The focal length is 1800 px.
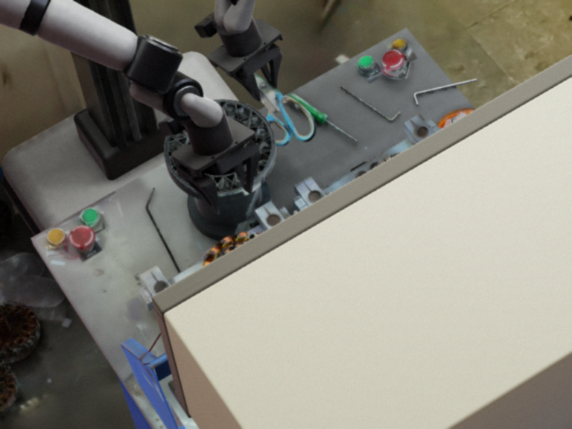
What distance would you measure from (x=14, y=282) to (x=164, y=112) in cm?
134.5

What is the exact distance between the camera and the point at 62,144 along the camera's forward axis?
3550 millimetres

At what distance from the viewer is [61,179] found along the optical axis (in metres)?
3.510

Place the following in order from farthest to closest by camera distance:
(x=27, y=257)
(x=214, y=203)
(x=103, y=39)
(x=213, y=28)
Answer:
(x=27, y=257) → (x=213, y=28) → (x=214, y=203) → (x=103, y=39)

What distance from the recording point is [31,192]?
350.5 centimetres

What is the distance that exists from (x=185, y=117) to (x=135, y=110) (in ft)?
3.484

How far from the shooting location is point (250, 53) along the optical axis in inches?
105.22

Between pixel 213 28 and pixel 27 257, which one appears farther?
pixel 27 257

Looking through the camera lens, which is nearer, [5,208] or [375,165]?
[375,165]

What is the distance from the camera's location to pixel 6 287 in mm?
3587

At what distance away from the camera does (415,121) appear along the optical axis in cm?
274.5

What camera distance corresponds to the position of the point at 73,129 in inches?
140.33

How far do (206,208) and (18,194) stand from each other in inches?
37.53

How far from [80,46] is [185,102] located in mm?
153

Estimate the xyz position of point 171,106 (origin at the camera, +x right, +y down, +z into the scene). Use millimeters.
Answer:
(-147, -140, 2315)

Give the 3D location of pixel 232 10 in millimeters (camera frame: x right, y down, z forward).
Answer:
(-78, -299, 2626)

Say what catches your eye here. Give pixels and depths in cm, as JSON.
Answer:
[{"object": "green screwdriver", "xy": [316, 114], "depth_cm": 280.8}, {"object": "blue handled scissors", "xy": [265, 91], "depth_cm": 275.8}, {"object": "red button", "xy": [83, 233], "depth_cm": 271.1}]

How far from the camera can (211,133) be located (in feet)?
7.774
